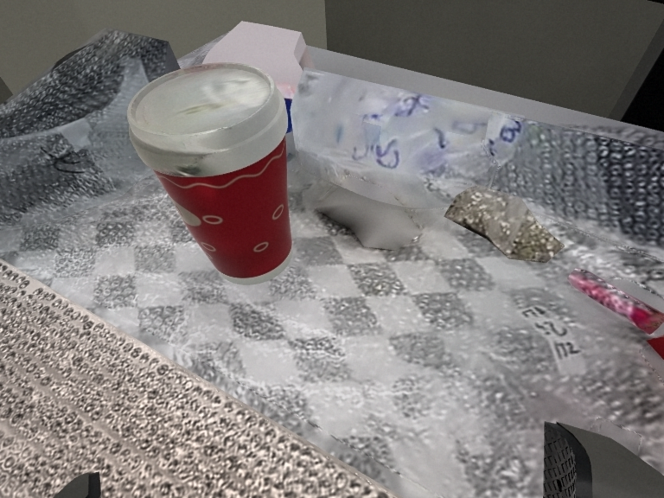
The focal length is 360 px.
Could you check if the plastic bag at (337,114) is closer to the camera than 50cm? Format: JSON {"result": true}
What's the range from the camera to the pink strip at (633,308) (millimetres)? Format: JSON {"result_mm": 230}
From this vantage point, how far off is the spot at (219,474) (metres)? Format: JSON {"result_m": 0.173}
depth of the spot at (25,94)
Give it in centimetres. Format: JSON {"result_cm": 34.5}
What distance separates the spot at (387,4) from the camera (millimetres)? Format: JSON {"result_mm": 1385}
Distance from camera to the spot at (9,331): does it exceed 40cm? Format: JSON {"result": false}
